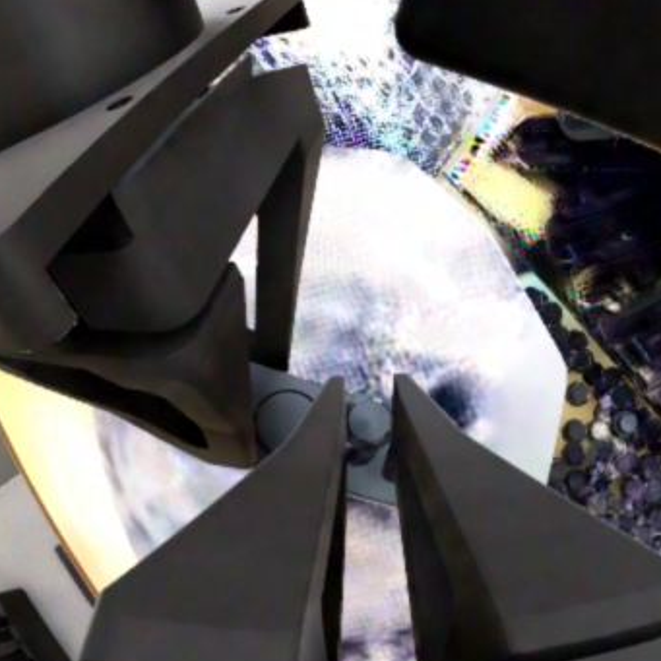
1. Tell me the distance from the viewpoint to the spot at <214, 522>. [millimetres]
58 mm
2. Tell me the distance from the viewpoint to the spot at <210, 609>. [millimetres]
44 mm
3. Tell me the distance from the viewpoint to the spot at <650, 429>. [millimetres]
236 mm
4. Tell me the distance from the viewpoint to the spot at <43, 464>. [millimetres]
251 mm
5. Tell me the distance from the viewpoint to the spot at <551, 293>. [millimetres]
267 mm
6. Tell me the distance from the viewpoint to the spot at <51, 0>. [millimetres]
55 mm
